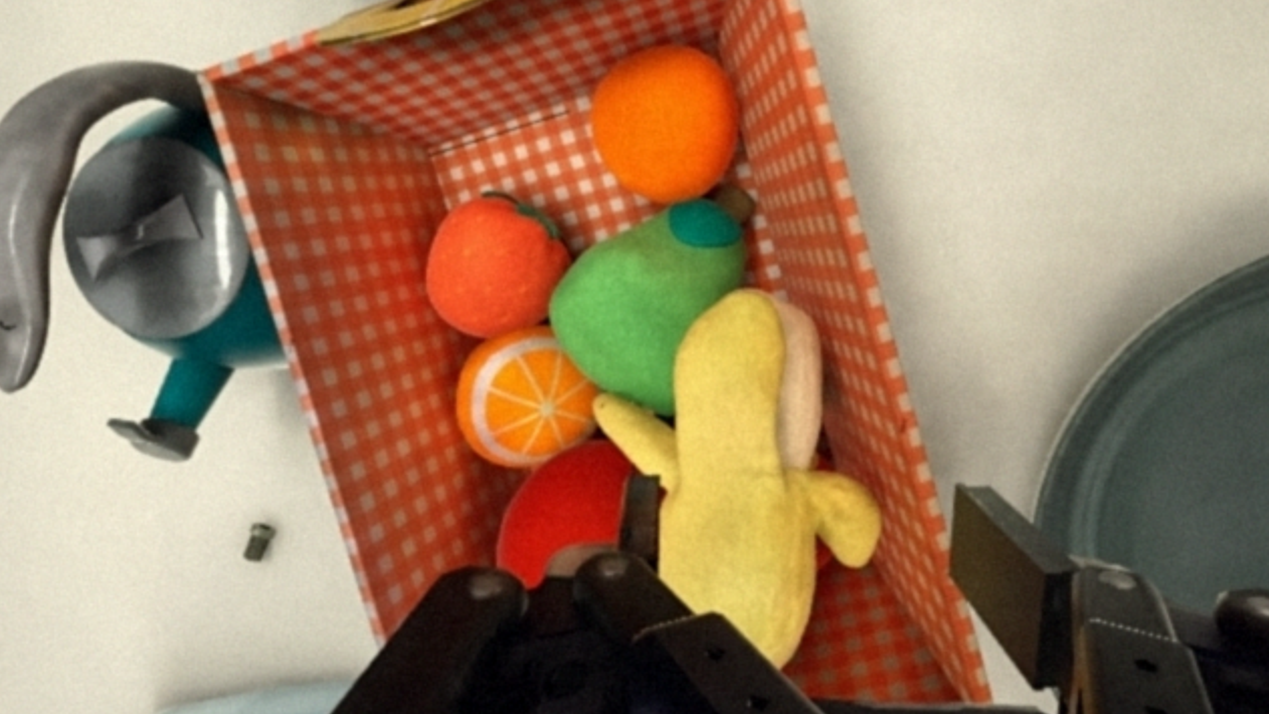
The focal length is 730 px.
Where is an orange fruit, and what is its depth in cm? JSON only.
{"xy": [640, 119], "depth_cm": 25.0}
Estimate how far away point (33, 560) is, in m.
0.359
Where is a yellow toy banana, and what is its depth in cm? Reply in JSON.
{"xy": [737, 457], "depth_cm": 20.2}
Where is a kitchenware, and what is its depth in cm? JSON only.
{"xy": [179, 240], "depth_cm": 25.0}
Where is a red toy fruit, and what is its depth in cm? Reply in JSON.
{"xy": [477, 284], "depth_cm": 25.7}
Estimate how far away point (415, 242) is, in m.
0.283
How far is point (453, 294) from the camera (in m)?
0.261
